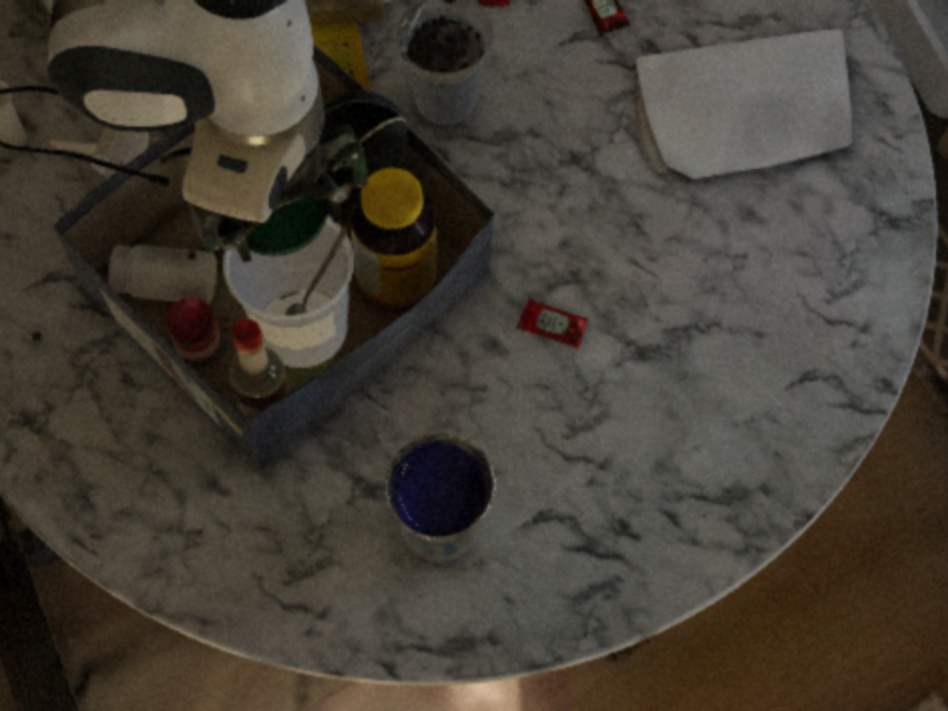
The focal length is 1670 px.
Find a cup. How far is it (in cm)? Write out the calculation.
Pixel: (444, 549)
Endpoints: (387, 471), (483, 516)
Apparent span = √((483 - 387)² + (516 - 471)²) = 106 px
True span ≈ 9.3 cm
Depth = focal length · true span / apparent span = 1670 · 9.3 / 106 = 146.5 cm
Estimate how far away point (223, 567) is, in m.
1.539
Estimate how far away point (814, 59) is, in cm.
176.3
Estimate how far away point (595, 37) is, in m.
1.771
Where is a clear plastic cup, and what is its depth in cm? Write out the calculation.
Pixel: (448, 97)
Endpoints: (405, 62), (484, 62)
Apparent span = 484 - 405 = 79 px
True span ≈ 7.5 cm
Depth = focal length · true span / apparent span = 1670 · 7.5 / 79 = 158.5 cm
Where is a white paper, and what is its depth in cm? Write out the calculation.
Pixel: (756, 83)
Endpoints: (634, 122), (849, 90)
Apparent span = √((849 - 634)² + (122 - 90)²) = 217 px
True span ≈ 22.9 cm
Depth = focal length · true span / apparent span = 1670 · 22.9 / 217 = 176.2 cm
